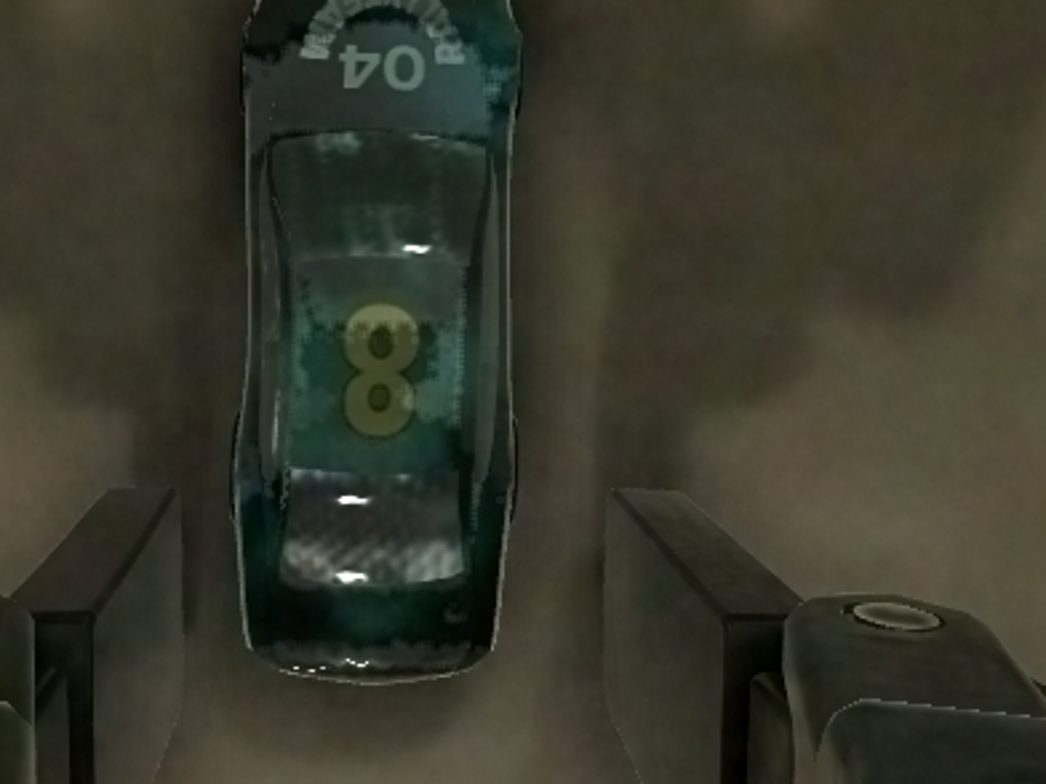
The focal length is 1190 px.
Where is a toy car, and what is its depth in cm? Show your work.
Location: (374, 372)
Edges: (248, 312), (509, 314)
Size in the image = √((509 − 248)² + (314 − 312)²) = 261 px
Physical size ≈ 2.4 cm
Depth = focal length × physical size / size in the image = 1190 × 2.4 / 261 = 10.9 cm
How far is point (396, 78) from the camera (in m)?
0.111
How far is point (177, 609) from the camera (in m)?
0.110
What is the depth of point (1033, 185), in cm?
12.4
